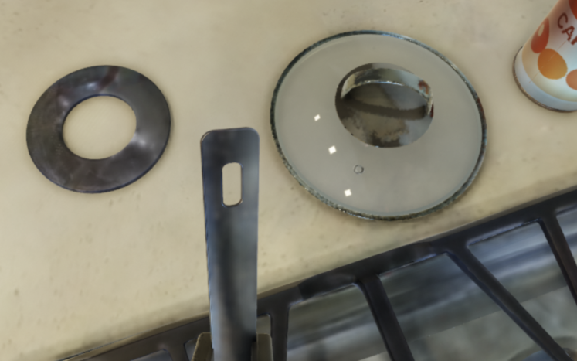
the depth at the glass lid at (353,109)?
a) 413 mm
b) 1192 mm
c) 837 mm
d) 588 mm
a)
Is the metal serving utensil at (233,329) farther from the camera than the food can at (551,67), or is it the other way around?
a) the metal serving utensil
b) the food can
b)
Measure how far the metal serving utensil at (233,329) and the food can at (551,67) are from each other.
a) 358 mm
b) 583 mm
a)
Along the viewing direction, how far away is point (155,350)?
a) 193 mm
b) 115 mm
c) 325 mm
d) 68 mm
c)
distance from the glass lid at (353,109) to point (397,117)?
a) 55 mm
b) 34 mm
b)
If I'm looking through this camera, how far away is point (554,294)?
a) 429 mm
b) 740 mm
a)
